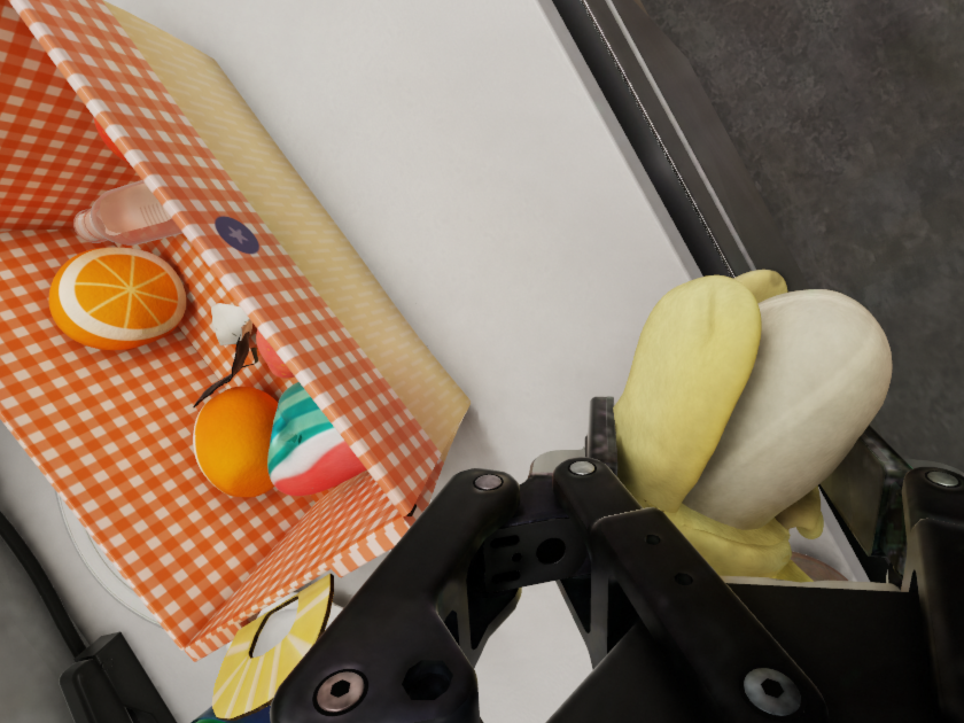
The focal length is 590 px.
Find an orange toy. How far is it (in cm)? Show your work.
Position in the image: (121, 308)
Edges: (117, 247), (117, 350)
Span in pixels = 350 - 247 = 103 px
Real span: about 5.5 cm
Distance = focal length * real span / span in pixels = 590 * 5.5 / 103 = 31.5 cm
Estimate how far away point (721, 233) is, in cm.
33.0
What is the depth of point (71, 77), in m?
0.203
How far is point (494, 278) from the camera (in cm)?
28.3
